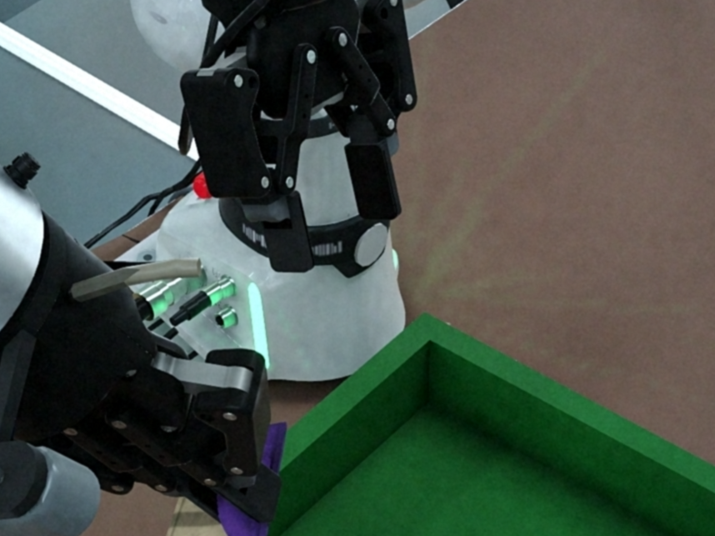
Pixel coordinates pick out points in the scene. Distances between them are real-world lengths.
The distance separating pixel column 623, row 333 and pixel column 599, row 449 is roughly 0.6ft.
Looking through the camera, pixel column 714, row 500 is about 6.0ft away.
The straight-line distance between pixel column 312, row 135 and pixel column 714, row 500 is 1.2ft.
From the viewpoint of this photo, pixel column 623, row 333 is 6.7ft away.
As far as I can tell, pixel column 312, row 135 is 6.0ft from the camera.
